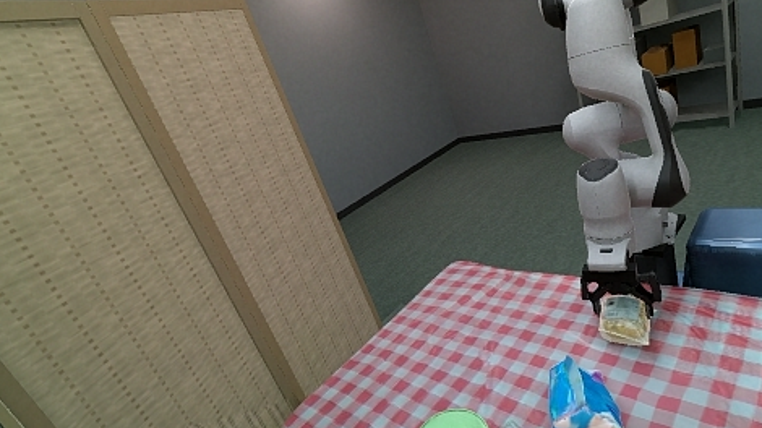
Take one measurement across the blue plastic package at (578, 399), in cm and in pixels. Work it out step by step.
Physical size ≈ 11.0 cm
Edges: (547, 399), (612, 399)
Apparent size = 612 - 547 = 65 px
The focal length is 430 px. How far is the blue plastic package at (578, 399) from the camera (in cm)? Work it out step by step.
Distance = focal length · physical size / apparent size = 430 · 11.0 / 65 = 72.8 cm
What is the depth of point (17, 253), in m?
0.733
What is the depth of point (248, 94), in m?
1.267
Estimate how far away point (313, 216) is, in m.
1.452
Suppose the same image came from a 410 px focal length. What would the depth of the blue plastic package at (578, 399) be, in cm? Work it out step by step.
Distance = focal length · physical size / apparent size = 410 · 11.0 / 65 = 69.4 cm
